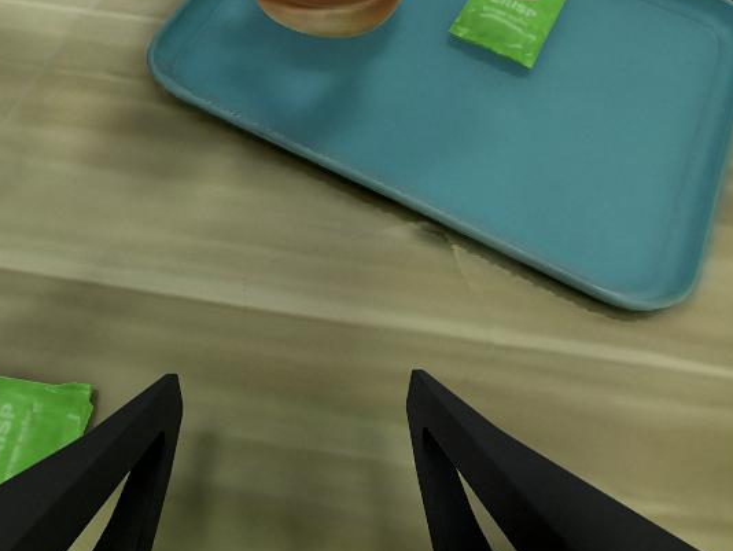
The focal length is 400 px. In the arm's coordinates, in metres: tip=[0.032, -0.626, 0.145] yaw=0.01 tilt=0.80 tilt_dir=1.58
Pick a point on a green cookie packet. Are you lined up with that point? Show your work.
Green cookie packet: pixel (512, 4)
Spot straight below the gripper: (296, 392)
Offset right in the picture: about 0.119 m
Offset up in the picture: about 0.211 m
Picture right, in the arm's axes = (cos(yaw), sin(yaw)) = (cos(0.01), sin(0.01)) = (1.000, 0.010)
Picture up, in the arm's axes = (-sin(yaw), cos(yaw)) = (-0.010, 1.000)
Move = offset right * picture right + offset up * picture up = 0.119 * (1.000, 0.010) + 0.211 * (-0.010, 1.000) = (0.117, 0.212) m
Goal = tip + move = (0.032, -0.626) + (0.117, 0.212) = (0.149, -0.414) m
Distance to move = sqrt(0.117^2 + 0.212^2) = 0.242 m
Lined up (within 0.02 m)? 0.242 >= 0.02, so no
